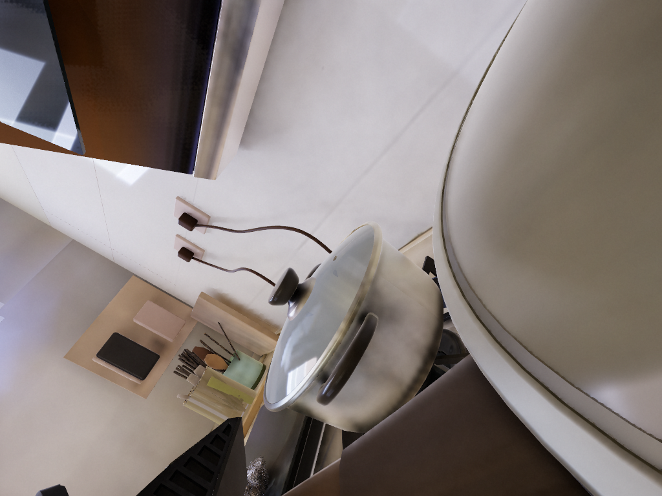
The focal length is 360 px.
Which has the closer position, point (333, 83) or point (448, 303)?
point (448, 303)

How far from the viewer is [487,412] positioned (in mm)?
80

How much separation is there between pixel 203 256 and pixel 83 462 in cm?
77.0

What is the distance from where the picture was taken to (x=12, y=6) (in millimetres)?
256

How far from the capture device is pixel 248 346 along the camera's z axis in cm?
137.9

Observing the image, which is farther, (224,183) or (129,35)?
(224,183)

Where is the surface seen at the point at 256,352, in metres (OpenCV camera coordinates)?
(-0.291, 0.407, 1.401)

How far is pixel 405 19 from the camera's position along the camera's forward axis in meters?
0.366

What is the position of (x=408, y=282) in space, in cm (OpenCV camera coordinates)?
(7.0, 3.1, 32.3)

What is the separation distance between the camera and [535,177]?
0.256ft

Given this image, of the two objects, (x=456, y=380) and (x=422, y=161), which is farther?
(x=422, y=161)

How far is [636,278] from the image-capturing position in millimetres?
49

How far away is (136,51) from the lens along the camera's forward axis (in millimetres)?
362

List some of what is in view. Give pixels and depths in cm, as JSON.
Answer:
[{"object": "dark power cord", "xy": [189, 221], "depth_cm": 82.7}, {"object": "steel pot", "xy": [390, 358], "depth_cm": 29.4}, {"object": "green utensil holder", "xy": [249, 367], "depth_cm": 125.9}, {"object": "cookware", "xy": [304, 354], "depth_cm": 29.9}, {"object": "translucent utensil holder", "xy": [213, 404], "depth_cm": 108.2}]

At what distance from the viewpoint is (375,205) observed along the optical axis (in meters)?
0.590

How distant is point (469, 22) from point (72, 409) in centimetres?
145.7

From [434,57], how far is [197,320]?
4.292 ft

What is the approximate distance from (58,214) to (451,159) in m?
1.416
